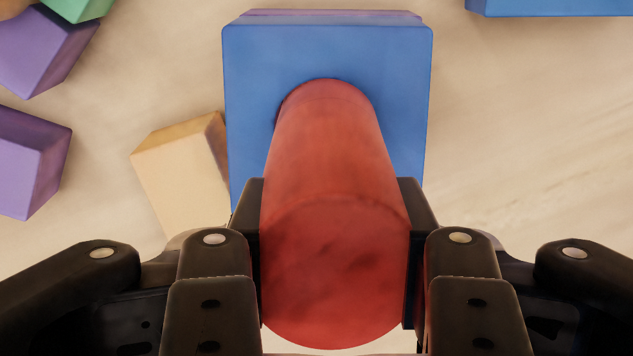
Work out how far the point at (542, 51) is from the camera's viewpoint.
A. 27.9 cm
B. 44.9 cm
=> A. 27.9 cm
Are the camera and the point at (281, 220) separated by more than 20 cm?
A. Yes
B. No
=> B. No
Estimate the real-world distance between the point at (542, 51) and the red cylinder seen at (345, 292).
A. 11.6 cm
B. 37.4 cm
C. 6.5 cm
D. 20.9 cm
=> D. 20.9 cm
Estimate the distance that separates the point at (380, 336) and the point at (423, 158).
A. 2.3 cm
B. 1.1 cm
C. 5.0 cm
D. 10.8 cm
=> D. 10.8 cm
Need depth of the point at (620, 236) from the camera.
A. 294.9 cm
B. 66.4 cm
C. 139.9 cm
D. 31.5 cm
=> D. 31.5 cm
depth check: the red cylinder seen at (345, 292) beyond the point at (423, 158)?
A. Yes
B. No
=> B. No
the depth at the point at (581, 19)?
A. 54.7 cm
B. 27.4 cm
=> B. 27.4 cm
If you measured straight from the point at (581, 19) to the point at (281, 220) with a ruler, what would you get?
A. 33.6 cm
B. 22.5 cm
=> B. 22.5 cm
